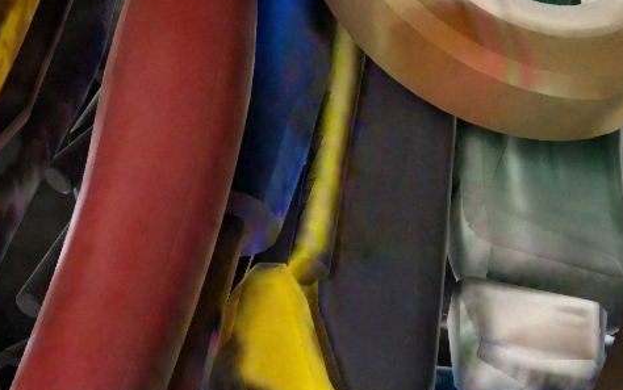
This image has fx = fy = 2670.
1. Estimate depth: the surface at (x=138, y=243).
The depth is 10.8 inches.
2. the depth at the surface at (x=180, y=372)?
Around 11.2 inches.
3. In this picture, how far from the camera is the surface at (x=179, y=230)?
About 10.9 inches.
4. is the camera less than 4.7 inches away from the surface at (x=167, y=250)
no
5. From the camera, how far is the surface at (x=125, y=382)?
10.4 inches, roughly.
